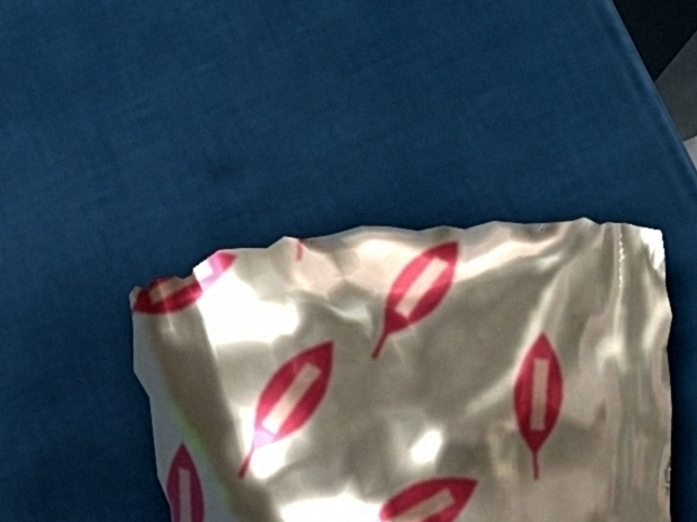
In camera coordinates, the gold packet near (333, 394) has a depth of 12.1 cm.
The distance separating the gold packet near (333, 394) and the spot at pixel (274, 520) is roughly 1.9 cm.
In camera coordinates, the spot at pixel (449, 403) has a depth of 12.1 cm.
Between the spot at pixel (274, 520) and the spot at pixel (336, 212), the one more in the foreground is the spot at pixel (274, 520).
The camera is separated from the spot at pixel (271, 66) by 16.5 cm.
